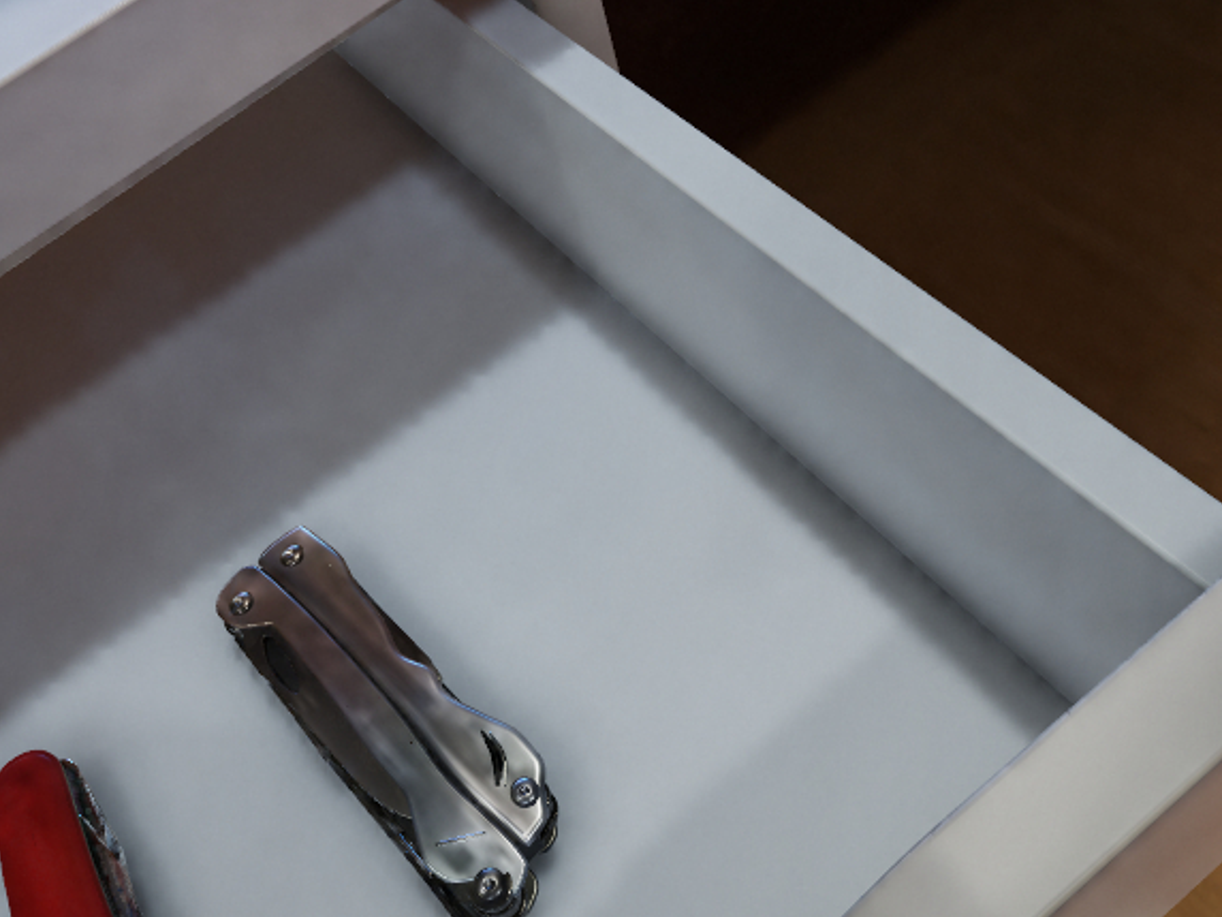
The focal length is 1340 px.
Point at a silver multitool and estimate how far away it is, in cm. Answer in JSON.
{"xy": [498, 815], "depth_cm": 25.8}
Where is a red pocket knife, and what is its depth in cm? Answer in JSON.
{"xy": [67, 851], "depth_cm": 28.0}
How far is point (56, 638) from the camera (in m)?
0.334
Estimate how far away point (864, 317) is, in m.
0.234
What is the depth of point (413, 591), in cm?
31.3
